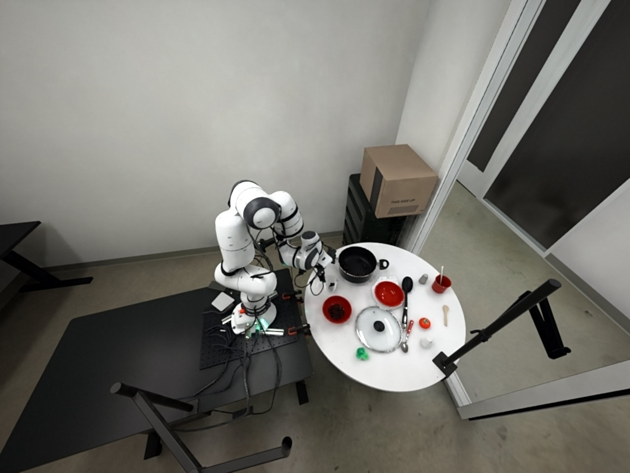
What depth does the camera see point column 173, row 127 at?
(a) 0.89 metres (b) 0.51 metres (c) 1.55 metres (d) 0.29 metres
(c) 1.55 metres
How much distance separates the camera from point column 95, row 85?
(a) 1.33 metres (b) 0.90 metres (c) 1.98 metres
(a) 1.33 metres
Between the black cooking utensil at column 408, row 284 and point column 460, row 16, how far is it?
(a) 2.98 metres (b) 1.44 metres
(b) 1.44 metres
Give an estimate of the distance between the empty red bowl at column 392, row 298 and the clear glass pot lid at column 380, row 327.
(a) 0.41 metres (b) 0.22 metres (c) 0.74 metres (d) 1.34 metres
(b) 0.22 metres
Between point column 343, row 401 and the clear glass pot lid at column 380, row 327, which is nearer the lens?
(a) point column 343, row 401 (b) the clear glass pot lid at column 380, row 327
(b) the clear glass pot lid at column 380, row 327
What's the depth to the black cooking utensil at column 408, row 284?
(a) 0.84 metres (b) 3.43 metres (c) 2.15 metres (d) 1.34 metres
(d) 1.34 metres
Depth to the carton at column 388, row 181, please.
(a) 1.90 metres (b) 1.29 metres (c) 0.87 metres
(b) 1.29 metres
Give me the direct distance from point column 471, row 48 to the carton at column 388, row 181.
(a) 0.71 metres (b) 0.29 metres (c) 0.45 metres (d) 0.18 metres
(a) 0.71 metres
